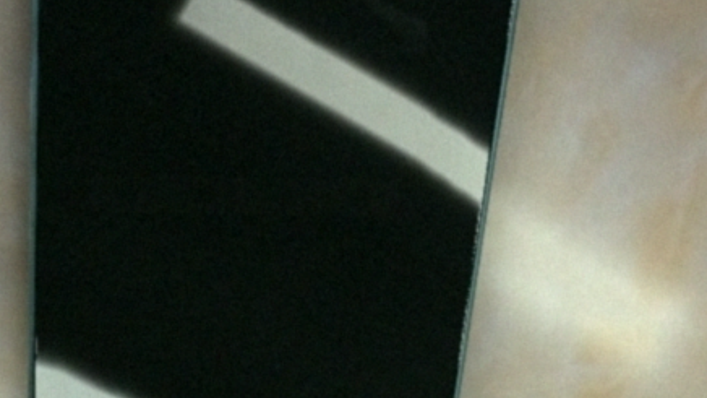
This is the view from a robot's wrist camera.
lateral correction for the spot at <571, 390>: right
the spot at <571, 390> distance along gripper axis (centimeters): 3.5
